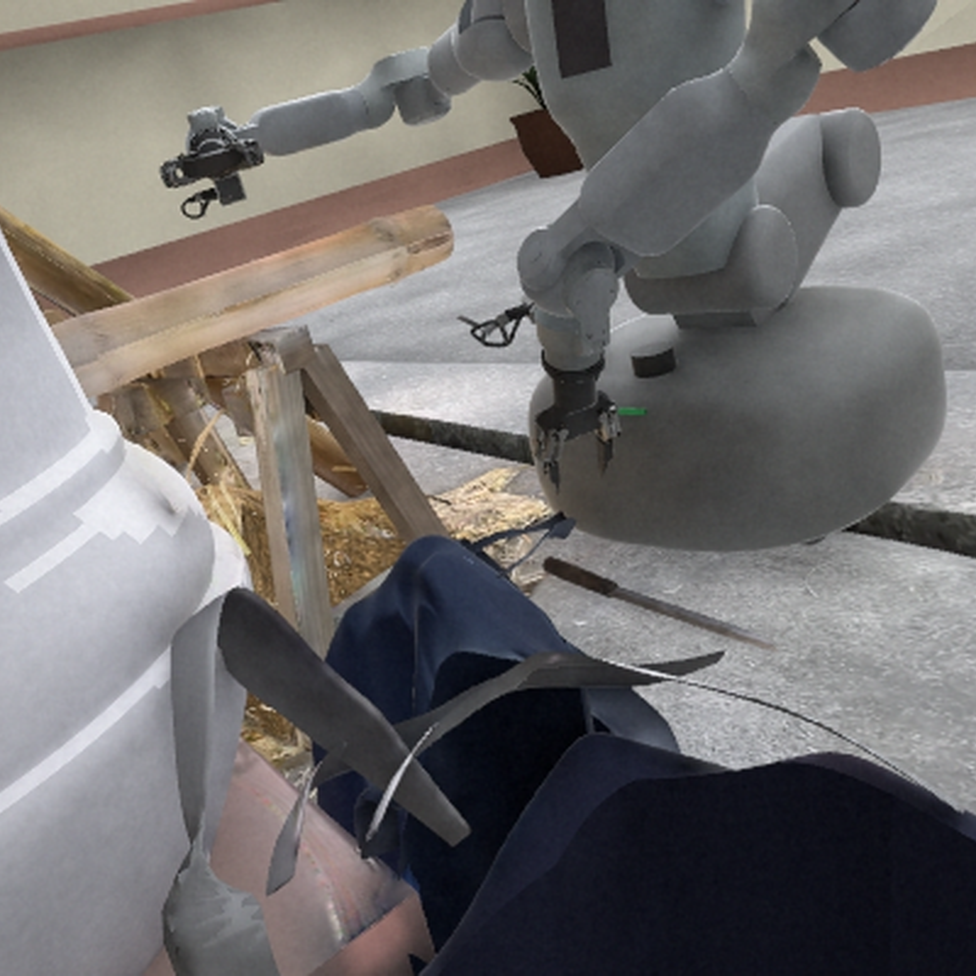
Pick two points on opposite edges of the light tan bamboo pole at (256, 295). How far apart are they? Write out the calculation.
True size ≈ 7.4 cm
Opposite edges: (246, 263), (267, 326)
Apparent size = √((267 - 246)² + (326 - 263)²) = 66 px
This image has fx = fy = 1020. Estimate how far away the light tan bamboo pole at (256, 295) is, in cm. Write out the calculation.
Depth = focal length × true size / apparent size = 1020 × 7.4 / 66 = 114.4 cm
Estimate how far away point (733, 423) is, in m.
1.238
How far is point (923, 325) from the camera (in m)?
1.387
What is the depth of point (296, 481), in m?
1.173
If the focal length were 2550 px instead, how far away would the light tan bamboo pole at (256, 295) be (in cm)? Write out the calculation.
Depth = focal length × true size / apparent size = 2550 × 7.4 / 66 = 285.9 cm
